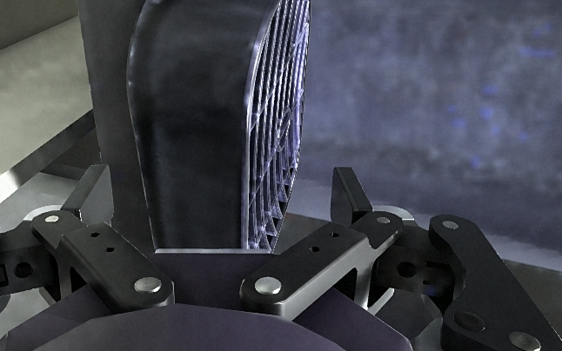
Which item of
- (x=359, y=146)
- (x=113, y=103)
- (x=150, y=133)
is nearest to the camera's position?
(x=150, y=133)

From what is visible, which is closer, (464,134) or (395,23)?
(395,23)

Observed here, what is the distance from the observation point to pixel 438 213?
0.31 meters

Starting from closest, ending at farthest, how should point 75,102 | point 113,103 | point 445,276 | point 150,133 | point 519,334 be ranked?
point 519,334 < point 445,276 < point 150,133 < point 113,103 < point 75,102

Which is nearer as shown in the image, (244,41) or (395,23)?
(244,41)

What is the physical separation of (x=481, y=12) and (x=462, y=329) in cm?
22.2

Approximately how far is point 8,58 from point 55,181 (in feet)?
0.38

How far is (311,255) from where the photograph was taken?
4.51 inches

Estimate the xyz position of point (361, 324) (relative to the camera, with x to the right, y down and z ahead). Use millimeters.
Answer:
(16, 31, 106)

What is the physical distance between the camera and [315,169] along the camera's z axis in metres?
0.34

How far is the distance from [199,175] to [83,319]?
0.268 feet

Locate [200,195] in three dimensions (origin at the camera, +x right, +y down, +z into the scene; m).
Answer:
(-0.030, 0.007, 0.185)

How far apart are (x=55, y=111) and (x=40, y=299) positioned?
0.13 metres

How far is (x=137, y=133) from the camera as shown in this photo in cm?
17.4

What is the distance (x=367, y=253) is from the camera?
12.8cm

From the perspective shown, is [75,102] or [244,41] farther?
[75,102]

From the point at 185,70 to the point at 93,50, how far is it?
60mm

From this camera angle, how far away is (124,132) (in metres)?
0.21

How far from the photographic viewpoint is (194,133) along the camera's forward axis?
0.546 feet

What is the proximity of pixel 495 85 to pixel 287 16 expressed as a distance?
6.40 inches

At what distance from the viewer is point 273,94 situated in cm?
18.8

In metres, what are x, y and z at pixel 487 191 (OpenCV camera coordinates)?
(0.128, 0.009, 0.320)

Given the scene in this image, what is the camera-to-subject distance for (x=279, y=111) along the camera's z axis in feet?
0.69
